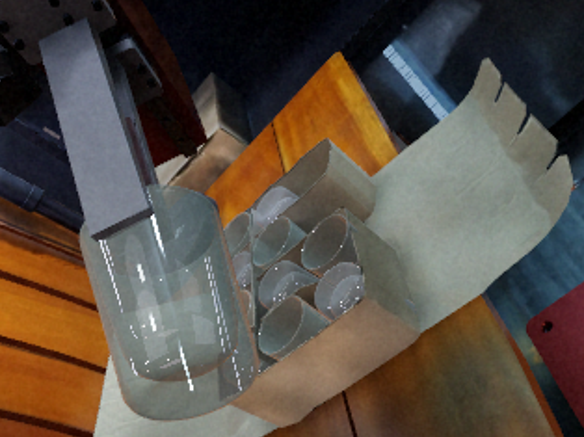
1. Which one is deeper in the image, the open cardboard box seen at [445, 244] or the dark grey stand seen at [26, 201]? Answer in a sentence.
From the camera's viewpoint, the farther of the dark grey stand seen at [26, 201] and the open cardboard box seen at [445, 244] is the dark grey stand.
2. What is the true 3D distance from the clear cup seen at [183, 296] to the dark grey stand seen at [26, 201]? Answer in a sentence.
Measured in 3D, the distance from the clear cup seen at [183, 296] to the dark grey stand seen at [26, 201] is 26 inches.
3. How much distance separates the camera from the clear cup seen at [183, 296]? Answer in a sentence.
As far as I can tell, the clear cup seen at [183, 296] is 7 inches from the camera.
